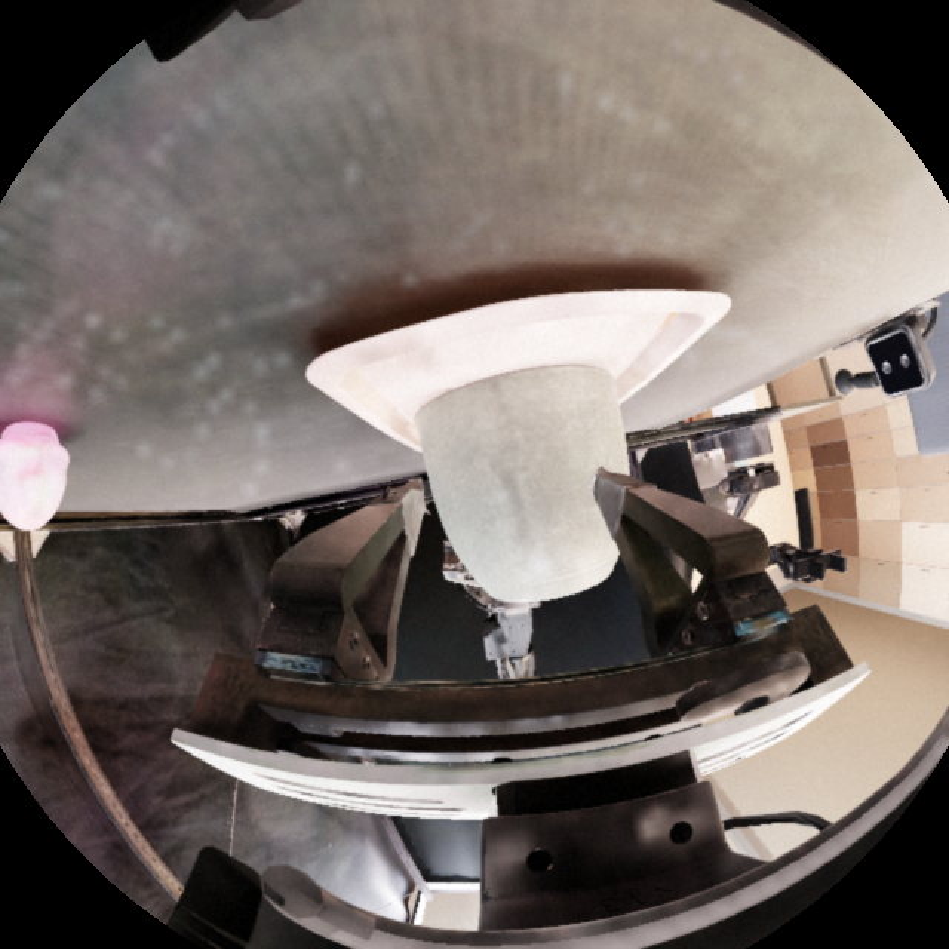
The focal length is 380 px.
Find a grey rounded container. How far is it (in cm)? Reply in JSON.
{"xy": [498, 444], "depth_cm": 16.7}
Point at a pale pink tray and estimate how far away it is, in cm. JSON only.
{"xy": [355, 371], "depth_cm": 12.9}
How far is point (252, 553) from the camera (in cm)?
61.6
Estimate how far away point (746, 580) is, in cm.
7.4
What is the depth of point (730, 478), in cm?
56.4
